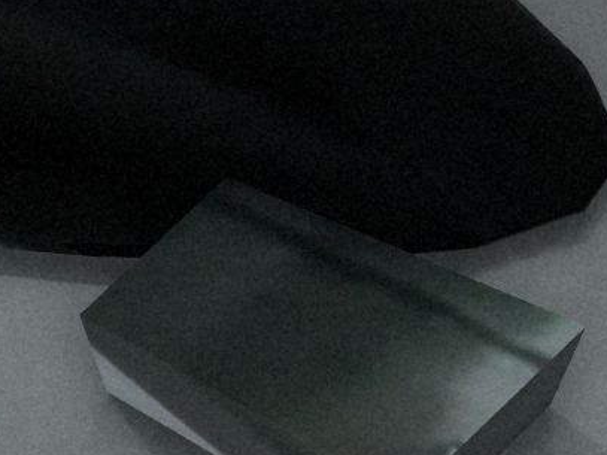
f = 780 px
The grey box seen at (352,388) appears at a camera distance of 12.0 cm.
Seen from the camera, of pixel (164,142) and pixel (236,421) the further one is pixel (164,142).
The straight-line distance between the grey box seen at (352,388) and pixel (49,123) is 9.4 cm.
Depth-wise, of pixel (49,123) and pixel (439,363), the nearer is pixel (439,363).
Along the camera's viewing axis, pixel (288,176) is 16.2 cm out.
